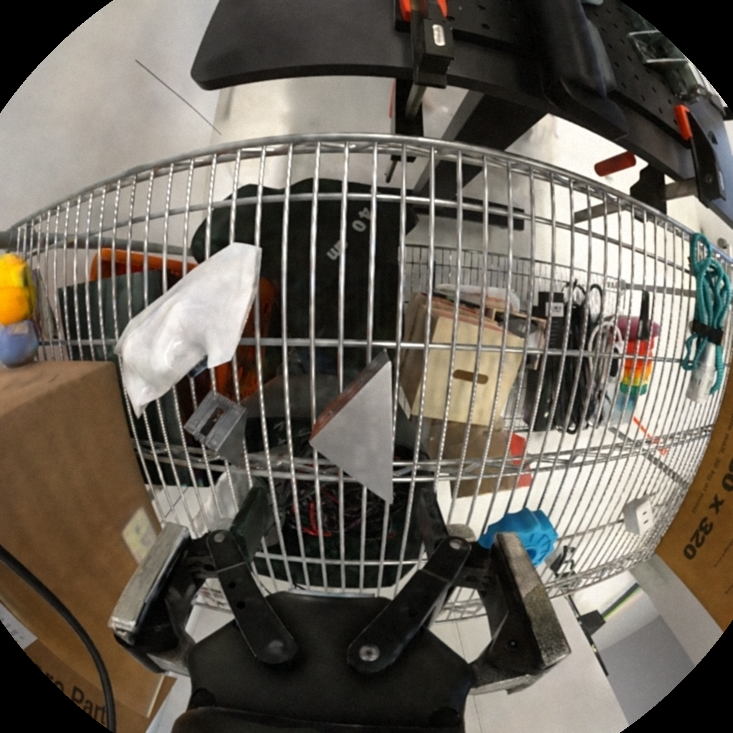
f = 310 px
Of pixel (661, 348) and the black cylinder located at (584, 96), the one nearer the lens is the black cylinder located at (584, 96).
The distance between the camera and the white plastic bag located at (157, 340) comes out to 15.3 cm.
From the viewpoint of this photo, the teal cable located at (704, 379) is 18.4 cm away.
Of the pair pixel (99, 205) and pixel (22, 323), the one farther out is pixel (99, 205).
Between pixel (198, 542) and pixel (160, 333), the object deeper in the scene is pixel (160, 333).
